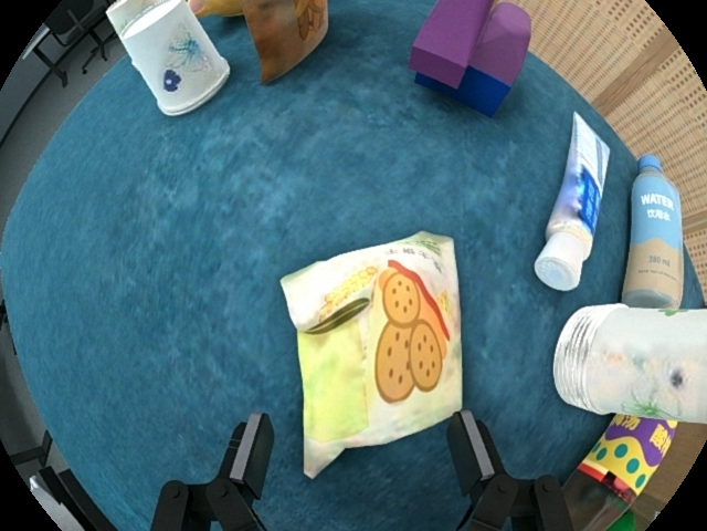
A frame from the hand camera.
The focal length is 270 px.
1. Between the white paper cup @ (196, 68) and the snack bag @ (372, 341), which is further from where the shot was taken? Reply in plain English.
The white paper cup is further away.
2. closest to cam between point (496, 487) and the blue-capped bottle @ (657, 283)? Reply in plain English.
The nearer one is point (496, 487).
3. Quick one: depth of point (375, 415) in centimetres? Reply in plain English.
It's roughly 11.0 cm from the lens.
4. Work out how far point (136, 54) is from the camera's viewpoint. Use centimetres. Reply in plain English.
That's 10.7 cm.
